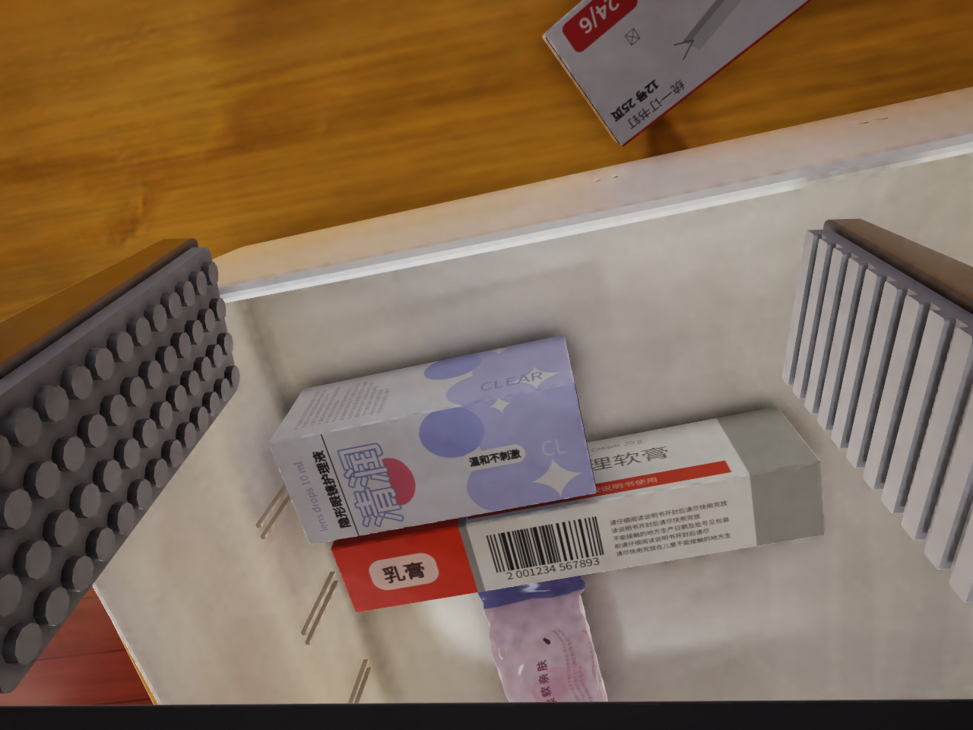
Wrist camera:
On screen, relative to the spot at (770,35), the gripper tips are lower.
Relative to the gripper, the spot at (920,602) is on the right.
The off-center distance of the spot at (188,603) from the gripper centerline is 75 mm to the left.
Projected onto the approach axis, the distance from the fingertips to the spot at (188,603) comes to 21 mm.
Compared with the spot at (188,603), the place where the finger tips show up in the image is higher.
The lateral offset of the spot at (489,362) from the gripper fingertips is 4 mm to the left.
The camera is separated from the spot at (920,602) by 246 mm.
